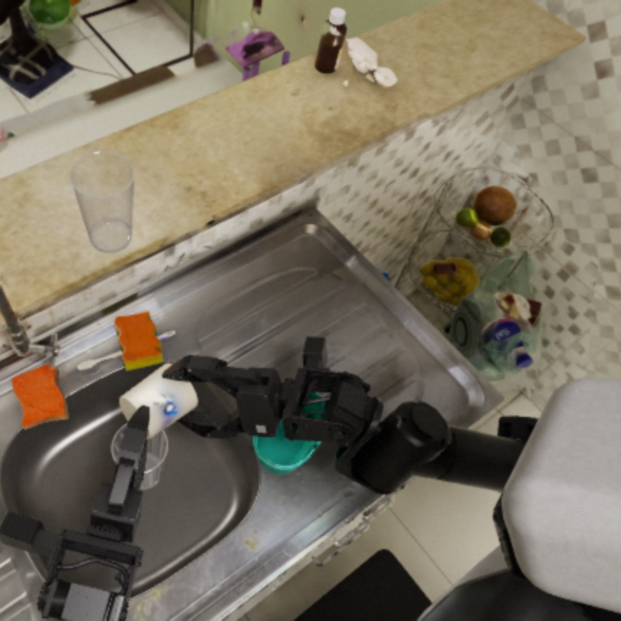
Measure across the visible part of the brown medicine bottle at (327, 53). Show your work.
True span ≈ 9.4 cm
Endpoints: (323, 73), (335, 24)
Span in the image = √((335 − 323)² + (73 − 24)²) = 50 px
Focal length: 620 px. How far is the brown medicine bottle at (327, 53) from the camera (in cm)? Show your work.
Distance from the camera = focal length × true span ÷ span in the image = 620 × 9.4 ÷ 50 = 116.6 cm
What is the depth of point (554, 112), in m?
1.510
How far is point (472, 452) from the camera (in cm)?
79.8
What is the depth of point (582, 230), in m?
1.594
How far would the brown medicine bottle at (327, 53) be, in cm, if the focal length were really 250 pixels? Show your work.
Distance from the camera = focal length × true span ÷ span in the image = 250 × 9.4 ÷ 50 = 47.0 cm
